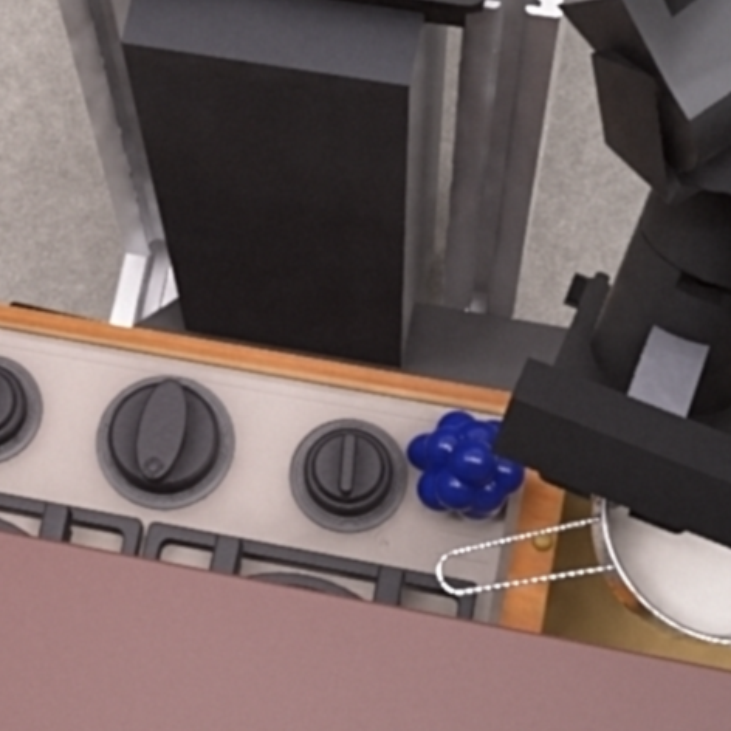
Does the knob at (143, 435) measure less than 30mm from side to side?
No.
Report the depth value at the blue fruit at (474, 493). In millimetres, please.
1040
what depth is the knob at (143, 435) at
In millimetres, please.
1068
